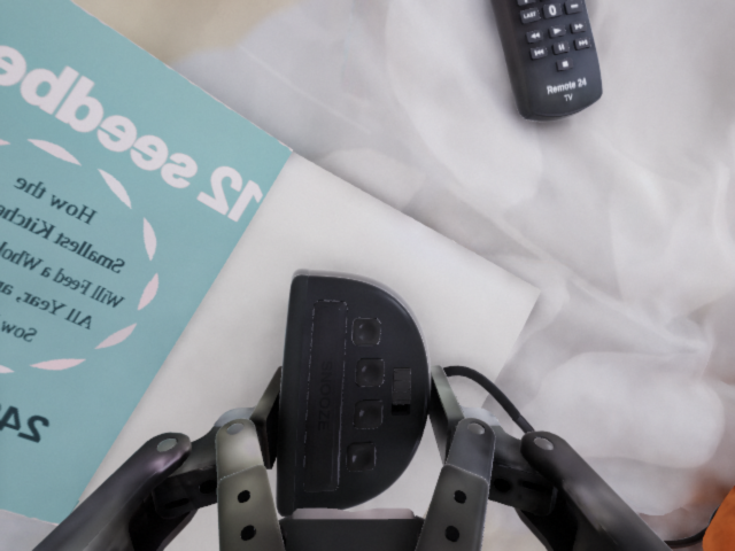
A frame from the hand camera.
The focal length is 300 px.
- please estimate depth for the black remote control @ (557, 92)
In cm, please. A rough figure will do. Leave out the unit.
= 18
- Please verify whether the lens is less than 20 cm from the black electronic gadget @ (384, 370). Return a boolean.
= true
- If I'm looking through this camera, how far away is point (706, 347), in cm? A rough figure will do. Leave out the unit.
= 19
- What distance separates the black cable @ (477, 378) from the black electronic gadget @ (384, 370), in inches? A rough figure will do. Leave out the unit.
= 2
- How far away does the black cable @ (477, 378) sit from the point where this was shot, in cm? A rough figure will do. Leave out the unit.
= 15
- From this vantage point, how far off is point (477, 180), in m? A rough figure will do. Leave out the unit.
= 0.19
